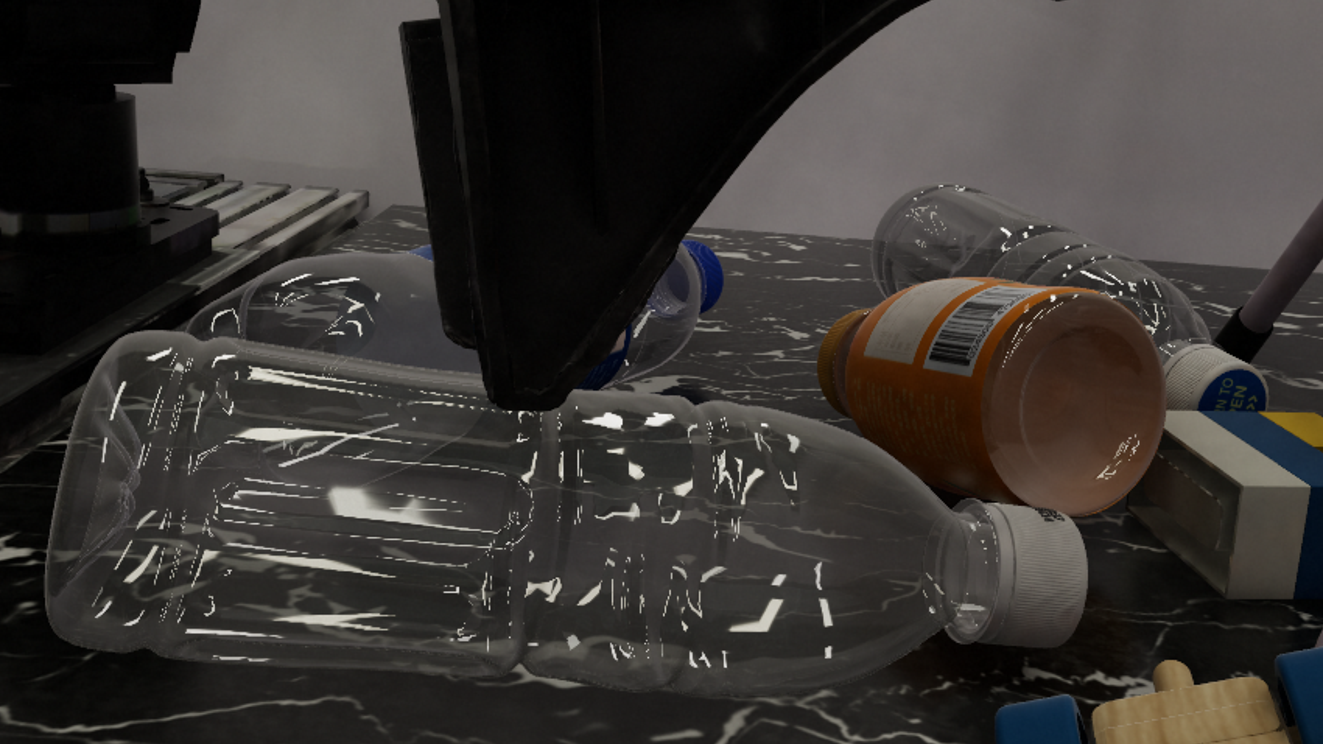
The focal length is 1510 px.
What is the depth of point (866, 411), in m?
0.456
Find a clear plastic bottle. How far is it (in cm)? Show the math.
Position in the image: (424, 478)
Edge pixels: (59, 481), (1011, 593)
Apparent size = √((1011 − 59)² + (593 − 481)²) = 959 px
Physical size ≈ 19.4 cm
Depth = focal length × physical size / apparent size = 1510 × 19.4 / 959 = 30.5 cm
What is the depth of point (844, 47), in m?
0.258
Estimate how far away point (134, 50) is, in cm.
59.0
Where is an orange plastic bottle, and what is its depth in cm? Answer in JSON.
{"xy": [976, 360], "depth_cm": 40.7}
